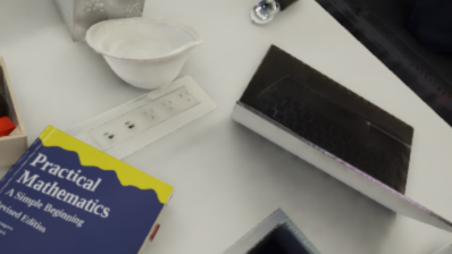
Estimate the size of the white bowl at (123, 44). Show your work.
Physical span: about 13.3 cm
Opposite edges: (114, 19), (179, 70)
Span in pixels = sqrt((179 - 114)^2 + (70 - 19)^2) = 83 px
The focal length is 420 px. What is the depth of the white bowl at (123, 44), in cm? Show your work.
Depth = focal length * physical span / span in pixels = 420 * 13.3 / 83 = 67.3 cm
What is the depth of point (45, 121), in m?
0.595
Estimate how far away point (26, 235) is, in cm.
46.6
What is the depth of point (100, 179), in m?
0.530
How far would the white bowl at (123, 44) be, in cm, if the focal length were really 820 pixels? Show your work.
Depth = focal length * physical span / span in pixels = 820 * 13.3 / 83 = 131.4 cm
